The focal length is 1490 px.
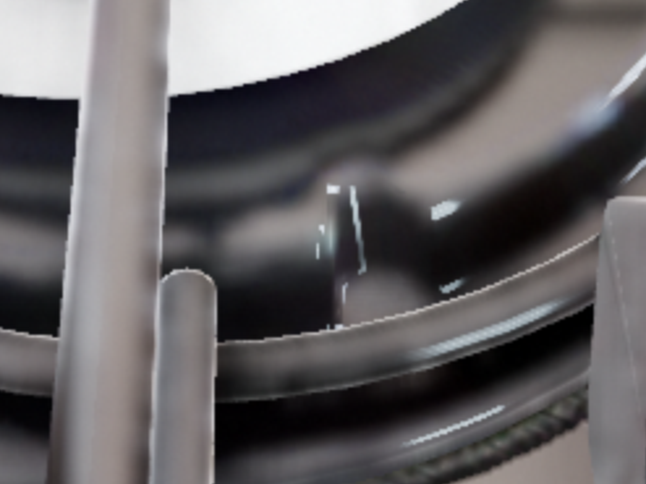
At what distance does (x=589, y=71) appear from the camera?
12.7 cm

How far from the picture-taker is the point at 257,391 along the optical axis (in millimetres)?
113

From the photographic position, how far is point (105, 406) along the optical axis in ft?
0.22

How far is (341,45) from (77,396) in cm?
5.9

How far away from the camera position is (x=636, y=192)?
0.434ft

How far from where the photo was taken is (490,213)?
0.404 feet

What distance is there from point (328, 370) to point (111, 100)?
0.136ft

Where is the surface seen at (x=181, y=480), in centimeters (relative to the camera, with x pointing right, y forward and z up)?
(-1.0, 10.3, -1.6)

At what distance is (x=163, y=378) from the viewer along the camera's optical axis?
0.355 ft

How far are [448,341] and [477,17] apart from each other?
32mm

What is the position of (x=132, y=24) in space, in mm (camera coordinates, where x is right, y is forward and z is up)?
(-10, 81, 12)

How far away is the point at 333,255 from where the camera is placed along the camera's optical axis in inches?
4.76

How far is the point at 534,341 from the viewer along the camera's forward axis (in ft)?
0.41

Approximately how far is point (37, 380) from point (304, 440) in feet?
0.07

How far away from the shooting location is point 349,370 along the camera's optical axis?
11.4 cm

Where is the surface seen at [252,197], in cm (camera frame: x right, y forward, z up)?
(-0.6, 12.0, 0.4)

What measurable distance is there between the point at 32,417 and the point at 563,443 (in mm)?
44

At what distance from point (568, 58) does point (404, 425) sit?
0.04 metres
